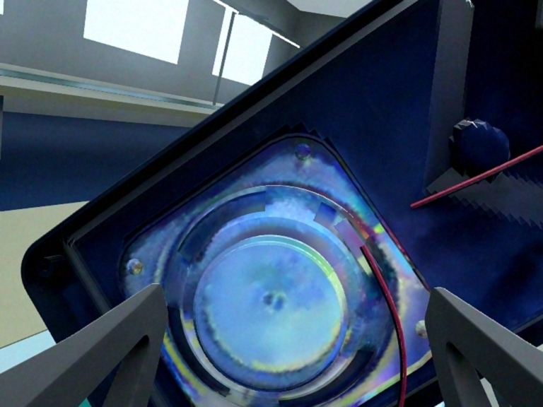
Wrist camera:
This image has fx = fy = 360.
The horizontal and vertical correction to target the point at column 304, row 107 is 3 millimetres to the right and 43 millimetres up.
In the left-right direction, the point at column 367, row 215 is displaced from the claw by 28 millimetres to the right.
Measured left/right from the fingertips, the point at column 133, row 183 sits 68 millimetres to the left.
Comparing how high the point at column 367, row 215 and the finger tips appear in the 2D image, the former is higher.
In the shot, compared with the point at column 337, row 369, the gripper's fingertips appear higher.
